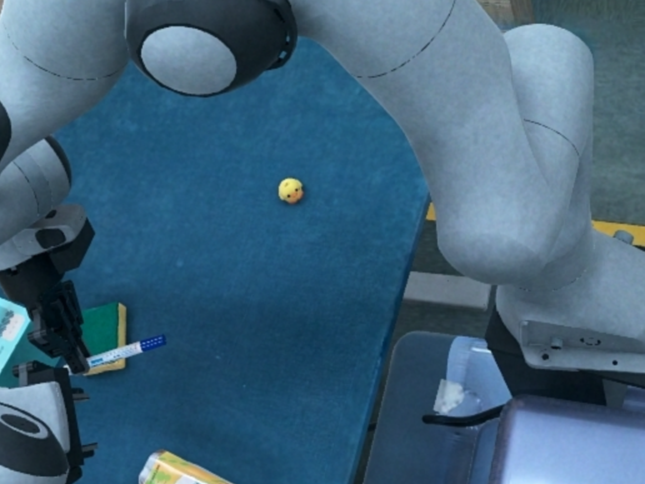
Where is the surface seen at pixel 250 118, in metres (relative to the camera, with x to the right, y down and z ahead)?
(-0.113, -0.195, 1.396)

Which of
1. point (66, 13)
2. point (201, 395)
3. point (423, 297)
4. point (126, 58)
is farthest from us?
point (423, 297)

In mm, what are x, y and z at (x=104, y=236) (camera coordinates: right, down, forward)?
(-341, -8, 1382)

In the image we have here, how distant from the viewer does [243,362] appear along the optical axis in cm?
120.0

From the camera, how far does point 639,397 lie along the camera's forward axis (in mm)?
1345

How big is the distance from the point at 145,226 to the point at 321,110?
1.064ft

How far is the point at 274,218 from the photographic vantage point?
4.241ft

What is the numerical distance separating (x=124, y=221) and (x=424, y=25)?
839 mm

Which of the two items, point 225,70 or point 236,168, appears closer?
point 225,70

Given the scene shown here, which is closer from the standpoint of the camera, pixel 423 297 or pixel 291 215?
pixel 291 215

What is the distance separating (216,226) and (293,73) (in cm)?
28.4

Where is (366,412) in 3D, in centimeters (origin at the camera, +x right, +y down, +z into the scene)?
(5.6, 21.3, 111.8)

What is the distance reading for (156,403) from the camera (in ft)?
3.98

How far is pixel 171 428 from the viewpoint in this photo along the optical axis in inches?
46.83

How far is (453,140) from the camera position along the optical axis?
2.362 feet

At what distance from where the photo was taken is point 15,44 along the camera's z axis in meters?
0.70

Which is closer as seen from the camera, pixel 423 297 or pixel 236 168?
pixel 236 168

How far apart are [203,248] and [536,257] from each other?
0.66 metres

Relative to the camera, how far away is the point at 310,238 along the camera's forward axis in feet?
4.12

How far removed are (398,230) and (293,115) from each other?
0.28 meters

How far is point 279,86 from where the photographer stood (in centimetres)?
140.6

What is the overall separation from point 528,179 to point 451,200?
65 millimetres

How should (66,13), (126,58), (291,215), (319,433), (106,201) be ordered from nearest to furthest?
(66,13), (126,58), (319,433), (291,215), (106,201)
